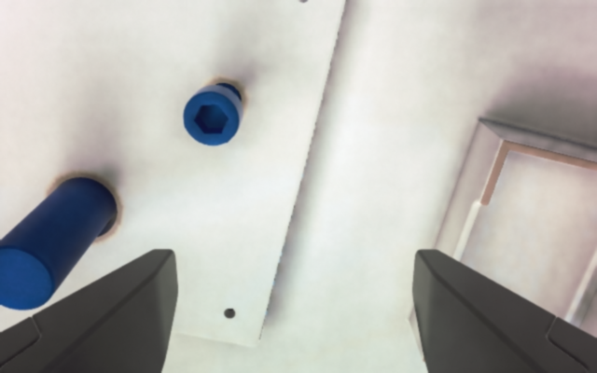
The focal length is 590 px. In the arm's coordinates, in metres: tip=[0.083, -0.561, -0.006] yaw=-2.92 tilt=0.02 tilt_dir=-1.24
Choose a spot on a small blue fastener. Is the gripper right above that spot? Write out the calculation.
Small blue fastener: at (215, 126)
Spot straight below the gripper: (296, 193)
Error right in the picture ≈ -0.018 m
Error up in the picture ≈ 0.023 m
Picture right, in the arm's axes = (cos(yaw), sin(yaw)) = (cos(-2.92), sin(-2.92)) = (-0.976, -0.220)
Picture up, in the arm's axes = (-sin(yaw), cos(yaw)) = (0.220, -0.976)
Move = error right · picture right + error up · picture up = -0.018 · (-0.976, -0.220) + 0.023 · (0.220, -0.976) = (0.023, -0.018) m
Goal = tip + move = (0.083, -0.561) + (0.023, -0.018) = (0.106, -0.579) m
Length of the move = √(0.023² + (-0.018)²) = 0.029 m
Lined up (within 0.02 m)? 0.029 ≥ 0.02, so no
